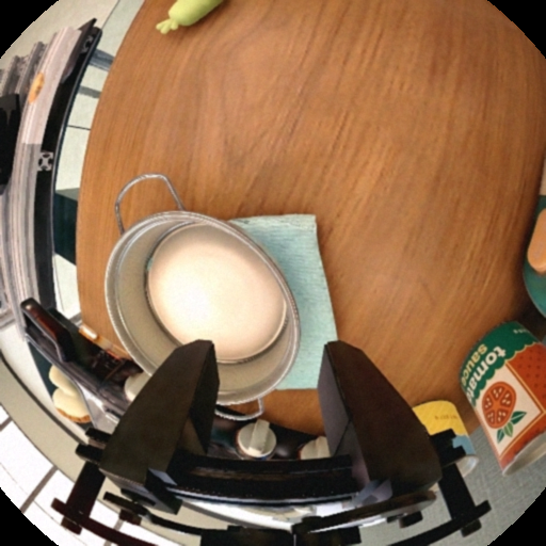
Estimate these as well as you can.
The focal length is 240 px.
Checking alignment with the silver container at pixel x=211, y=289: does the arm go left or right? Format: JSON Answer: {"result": "left"}
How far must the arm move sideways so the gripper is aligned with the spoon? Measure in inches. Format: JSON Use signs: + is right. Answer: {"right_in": -1.7}
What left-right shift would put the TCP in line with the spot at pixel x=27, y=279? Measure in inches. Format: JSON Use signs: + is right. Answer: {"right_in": -11.8}
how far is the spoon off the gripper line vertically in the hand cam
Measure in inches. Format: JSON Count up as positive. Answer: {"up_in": 6.5}
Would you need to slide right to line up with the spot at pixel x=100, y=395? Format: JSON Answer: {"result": false}
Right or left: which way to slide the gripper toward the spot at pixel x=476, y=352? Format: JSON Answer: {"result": "right"}
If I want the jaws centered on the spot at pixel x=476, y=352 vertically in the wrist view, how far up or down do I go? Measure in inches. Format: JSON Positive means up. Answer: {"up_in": -1.1}
